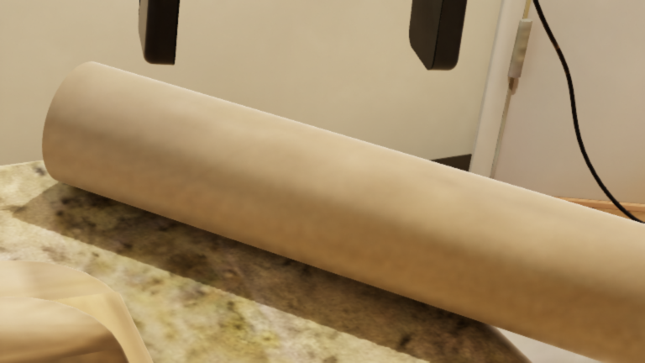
* **the point at (x=126, y=232) camera distance:** 16.5 inches
* **the brown cylinder seen at (x=374, y=206) camera depth:** 15.0 inches
* **distance camera to the point at (x=24, y=78):** 67.9 inches
